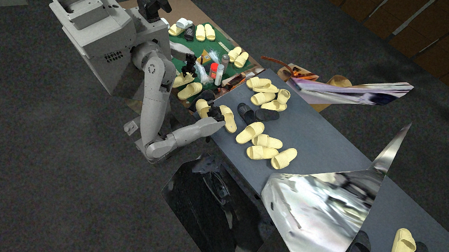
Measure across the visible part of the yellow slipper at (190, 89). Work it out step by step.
Real span ≈ 25.7 cm
Edge pixels: (177, 96), (201, 84)
Apparent span = √((201 − 177)² + (96 − 84)²) = 27 px
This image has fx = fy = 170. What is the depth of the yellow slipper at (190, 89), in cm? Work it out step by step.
Distance = focal length × real span / apparent span = 170 × 25.7 / 27 = 161.8 cm
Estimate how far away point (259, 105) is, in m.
1.502
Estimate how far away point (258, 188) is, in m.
1.191
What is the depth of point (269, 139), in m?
1.351
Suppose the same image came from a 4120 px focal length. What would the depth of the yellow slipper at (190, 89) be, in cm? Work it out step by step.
Distance = focal length × real span / apparent span = 4120 × 25.7 / 27 = 3921.6 cm
